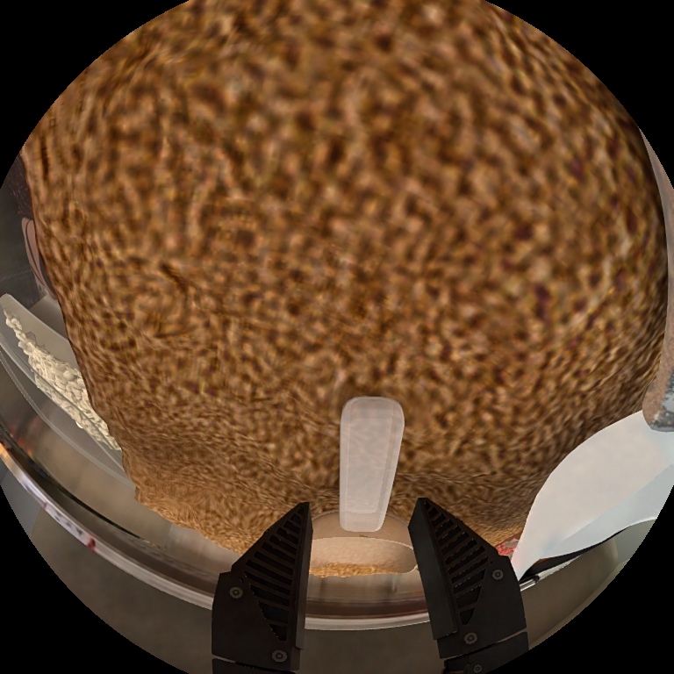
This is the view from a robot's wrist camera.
### In this picture, how far from the camera is the clear plastic scoop at <363, 527>? No need to be exact. Use a full sentence.
The scene depth at the clear plastic scoop at <363, 527> is 10 centimetres.

### What's the distance from my viewpoint to pixel <111, 415>? No need to be exact. Use a full sentence.
From the viewpoint of this photo, pixel <111, 415> is 10 centimetres away.

### Is pixel <241, 260> at less than 4 centimetres from the camera? (yes/no)
No.

### How distant is pixel <241, 260> from the clear plastic scoop at <363, 527>? No need to be exact. Use a full sentence.
A string stretched from the clear plastic scoop at <363, 527> to pixel <241, 260> would measure 13 centimetres.

### Please report the distance between the lens and pixel <197, 476>. No need to be exact. Tell me briefly.
In camera coordinates, pixel <197, 476> has a depth of 14 centimetres.

